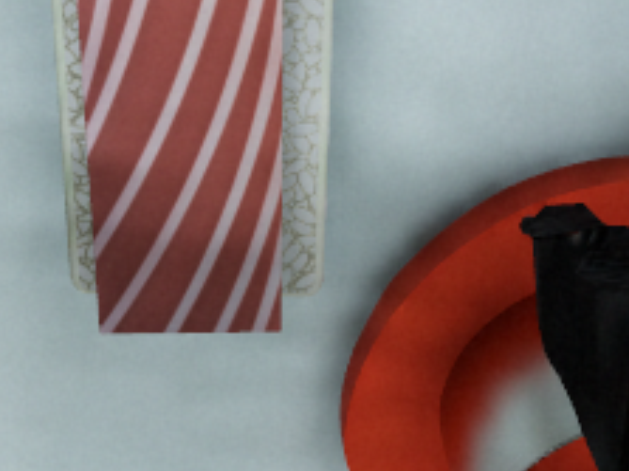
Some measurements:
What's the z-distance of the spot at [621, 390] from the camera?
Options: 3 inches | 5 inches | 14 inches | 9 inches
5 inches

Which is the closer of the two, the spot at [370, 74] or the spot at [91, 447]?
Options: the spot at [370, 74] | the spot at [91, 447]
the spot at [370, 74]

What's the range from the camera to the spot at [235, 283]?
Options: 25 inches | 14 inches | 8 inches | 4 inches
8 inches

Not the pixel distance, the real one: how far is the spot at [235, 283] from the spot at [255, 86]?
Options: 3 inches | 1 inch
1 inch

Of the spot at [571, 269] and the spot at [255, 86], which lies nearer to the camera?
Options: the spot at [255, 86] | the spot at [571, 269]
the spot at [571, 269]

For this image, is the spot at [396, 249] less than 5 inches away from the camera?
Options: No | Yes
No

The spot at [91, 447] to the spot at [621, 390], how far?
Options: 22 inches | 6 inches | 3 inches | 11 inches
6 inches

